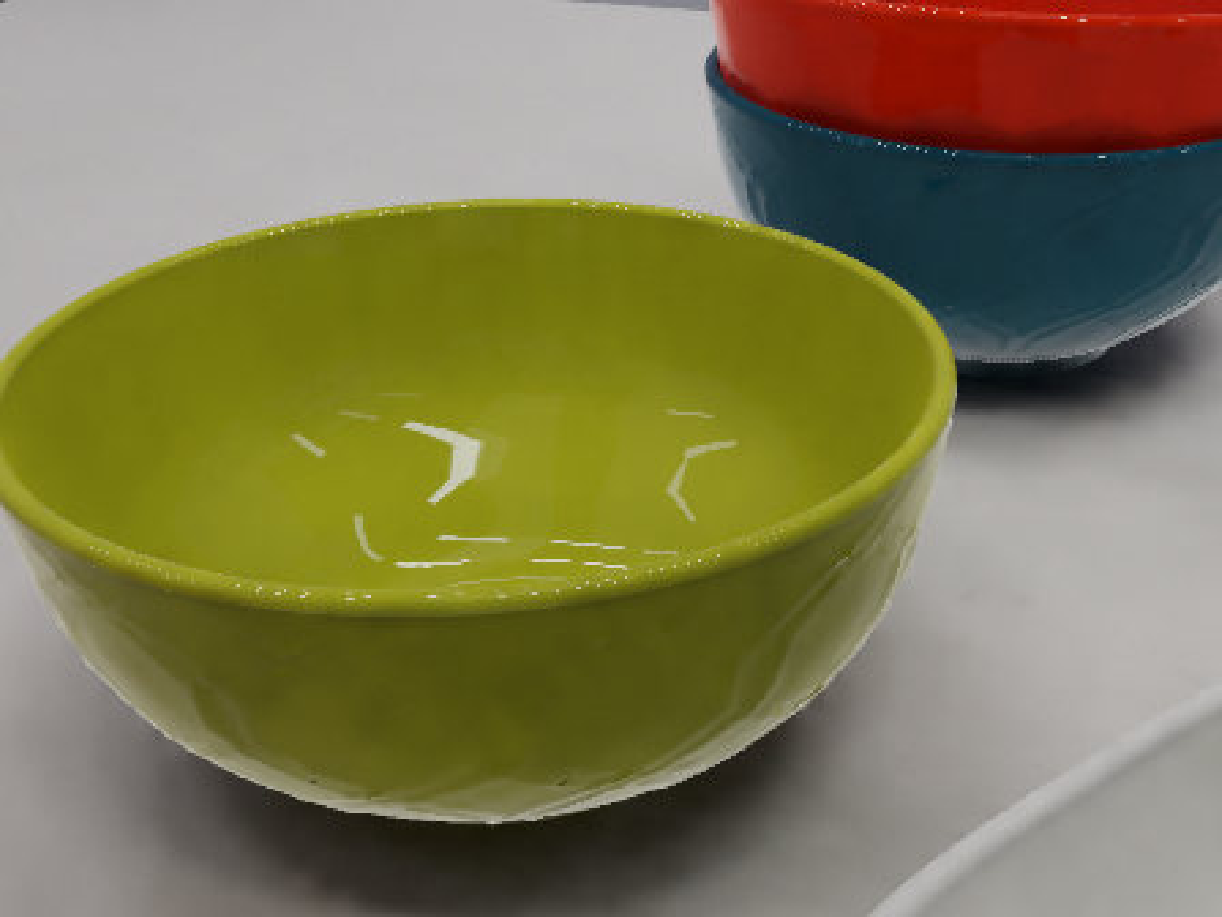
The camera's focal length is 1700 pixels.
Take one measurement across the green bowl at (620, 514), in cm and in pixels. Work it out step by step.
Real size ~ 9.5 cm
Edges: (0, 511), (924, 511)
Apparent size = 924 - 0 = 924 px
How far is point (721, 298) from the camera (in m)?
0.248
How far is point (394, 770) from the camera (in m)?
0.174
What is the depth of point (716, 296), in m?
0.248
